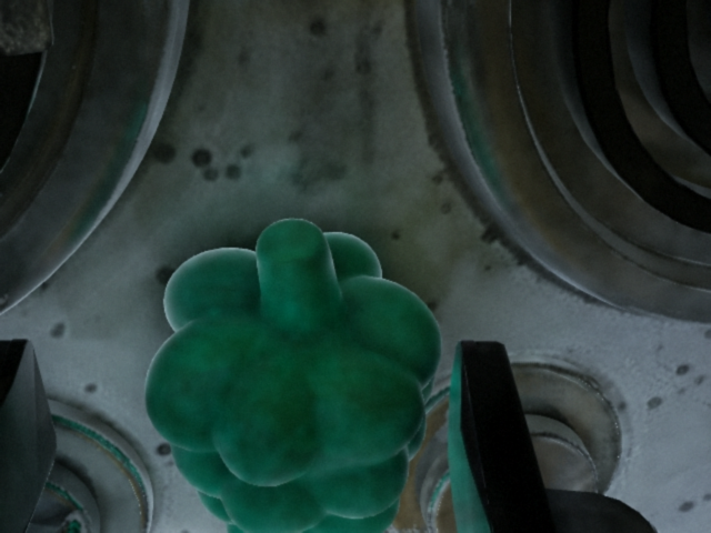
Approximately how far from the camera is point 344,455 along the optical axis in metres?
0.108

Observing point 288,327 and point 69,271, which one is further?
point 69,271

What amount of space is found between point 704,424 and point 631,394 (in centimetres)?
2.2

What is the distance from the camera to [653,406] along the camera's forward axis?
17.4 centimetres

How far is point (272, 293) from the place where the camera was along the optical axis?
106 millimetres

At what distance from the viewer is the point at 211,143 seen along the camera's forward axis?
5.00 inches

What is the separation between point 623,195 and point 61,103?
0.091 meters

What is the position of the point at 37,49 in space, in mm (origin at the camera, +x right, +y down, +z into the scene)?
(-37, -25, 97)

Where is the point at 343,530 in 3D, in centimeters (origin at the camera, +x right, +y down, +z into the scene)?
(-0.2, 3.9, 12.3)

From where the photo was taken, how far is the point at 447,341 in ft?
0.507

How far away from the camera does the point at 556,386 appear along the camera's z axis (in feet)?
0.528

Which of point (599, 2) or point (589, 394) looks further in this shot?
point (589, 394)

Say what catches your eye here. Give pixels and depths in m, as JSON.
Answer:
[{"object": "green grapes", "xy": [328, 415], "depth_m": 0.105}]

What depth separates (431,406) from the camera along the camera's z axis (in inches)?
6.18

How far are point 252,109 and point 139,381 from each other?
53 millimetres

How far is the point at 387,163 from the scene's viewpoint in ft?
0.441

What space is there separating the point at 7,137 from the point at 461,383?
6.3 centimetres
